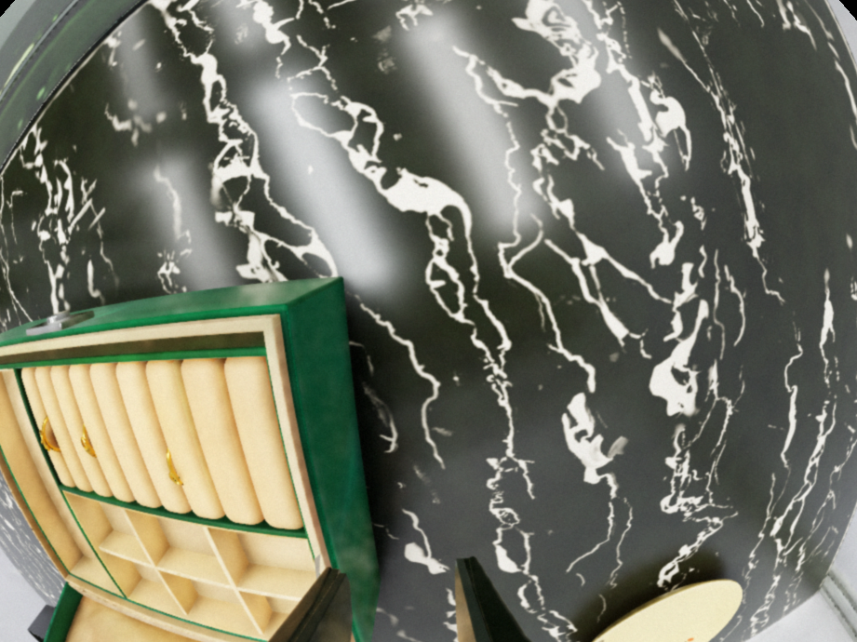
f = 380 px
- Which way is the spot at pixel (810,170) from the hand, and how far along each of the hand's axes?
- right: 20.8 centimetres, up: 15.8 centimetres and forward: 3.9 centimetres
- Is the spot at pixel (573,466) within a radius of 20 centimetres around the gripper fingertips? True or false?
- true
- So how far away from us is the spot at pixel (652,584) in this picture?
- 20.7 centimetres
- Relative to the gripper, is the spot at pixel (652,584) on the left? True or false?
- false
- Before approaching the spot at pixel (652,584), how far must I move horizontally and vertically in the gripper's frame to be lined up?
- right: 16.1 centimetres and down: 9.4 centimetres
